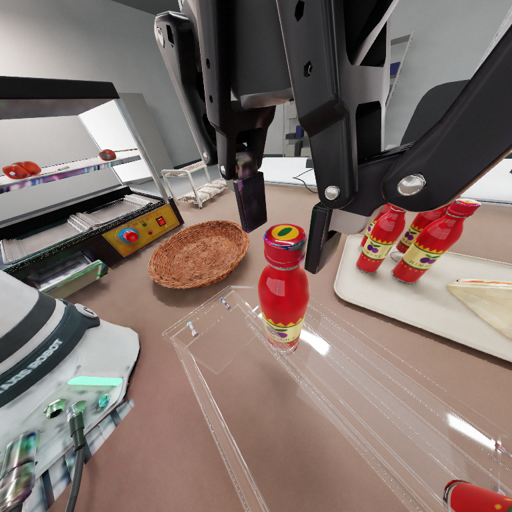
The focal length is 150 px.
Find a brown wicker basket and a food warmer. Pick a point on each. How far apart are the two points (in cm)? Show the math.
Brown wicker basket: pixel (213, 278), depth ≈ 35.1 cm
Food warmer: pixel (134, 173), depth ≈ 59.0 cm
Gap across the image ≈ 53.2 cm
Depth gap = 59.0 - 35.1 = 23.9 cm
Total distance = √(gap across the image² + depth gap²) = √(53.2² + 23.9²) = 58.3 cm
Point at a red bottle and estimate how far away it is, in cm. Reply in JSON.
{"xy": [414, 266], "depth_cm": 31.5}
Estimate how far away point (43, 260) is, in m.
0.38
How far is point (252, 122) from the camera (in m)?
0.07
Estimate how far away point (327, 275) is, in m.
0.39
